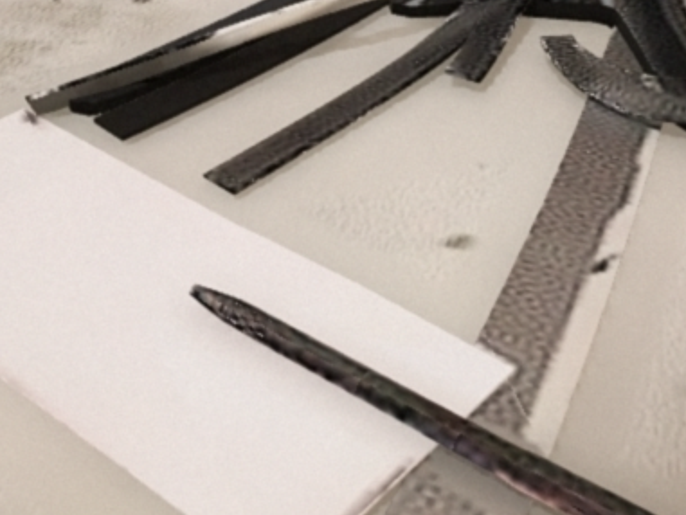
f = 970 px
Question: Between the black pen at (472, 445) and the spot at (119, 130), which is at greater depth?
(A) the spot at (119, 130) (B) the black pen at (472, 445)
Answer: A

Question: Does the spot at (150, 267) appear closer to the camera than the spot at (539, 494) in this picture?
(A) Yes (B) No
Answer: B

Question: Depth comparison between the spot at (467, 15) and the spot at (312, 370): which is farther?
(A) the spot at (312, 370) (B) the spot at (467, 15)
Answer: B

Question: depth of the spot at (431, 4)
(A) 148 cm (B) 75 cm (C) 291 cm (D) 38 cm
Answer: D

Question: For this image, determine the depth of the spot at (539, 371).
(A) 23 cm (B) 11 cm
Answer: A

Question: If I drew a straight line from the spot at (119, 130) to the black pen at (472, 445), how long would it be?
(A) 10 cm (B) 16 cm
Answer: B

